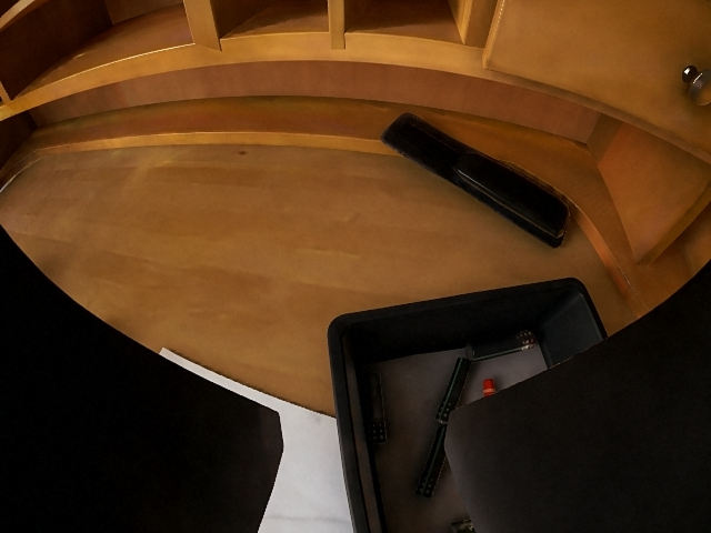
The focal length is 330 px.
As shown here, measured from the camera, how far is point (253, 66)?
32.6 centimetres

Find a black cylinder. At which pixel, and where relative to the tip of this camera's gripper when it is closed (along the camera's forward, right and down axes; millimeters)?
[453,388], offset (117, 59, 37)

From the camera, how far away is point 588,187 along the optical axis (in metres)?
0.281

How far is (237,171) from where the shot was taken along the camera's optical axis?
0.311 m

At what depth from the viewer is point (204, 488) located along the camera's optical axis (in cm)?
3.2

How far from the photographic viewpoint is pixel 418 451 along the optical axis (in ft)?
0.576

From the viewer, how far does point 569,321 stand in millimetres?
188

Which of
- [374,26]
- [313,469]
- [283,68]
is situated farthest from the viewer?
[283,68]

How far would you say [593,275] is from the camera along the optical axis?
0.244 meters

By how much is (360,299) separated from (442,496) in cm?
14.7

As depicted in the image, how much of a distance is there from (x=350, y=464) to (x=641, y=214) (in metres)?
0.318

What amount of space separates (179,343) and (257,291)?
73 mm

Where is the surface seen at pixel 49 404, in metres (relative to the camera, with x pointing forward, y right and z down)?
(0.013, -0.020, 0.009)

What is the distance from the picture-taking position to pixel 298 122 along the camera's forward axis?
0.325 metres

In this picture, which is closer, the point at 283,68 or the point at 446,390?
the point at 446,390

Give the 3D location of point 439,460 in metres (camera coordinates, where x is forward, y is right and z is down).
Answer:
(0.164, 0.049, 0.112)

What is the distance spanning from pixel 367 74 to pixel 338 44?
207 mm

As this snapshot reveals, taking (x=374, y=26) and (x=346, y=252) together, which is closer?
(x=374, y=26)
